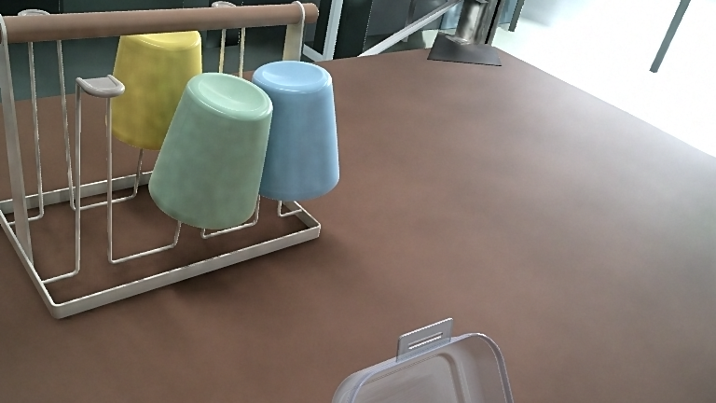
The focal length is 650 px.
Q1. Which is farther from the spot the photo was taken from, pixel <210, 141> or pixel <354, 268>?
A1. Pixel <354, 268>

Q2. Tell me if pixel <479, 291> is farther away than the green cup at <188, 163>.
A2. Yes

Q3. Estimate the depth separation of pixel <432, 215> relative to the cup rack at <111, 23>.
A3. Approximately 222 millimetres

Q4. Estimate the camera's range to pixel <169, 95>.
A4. Approximately 488 millimetres

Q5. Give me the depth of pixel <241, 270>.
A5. Approximately 515 millimetres

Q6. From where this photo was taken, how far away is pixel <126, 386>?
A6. Approximately 401 millimetres

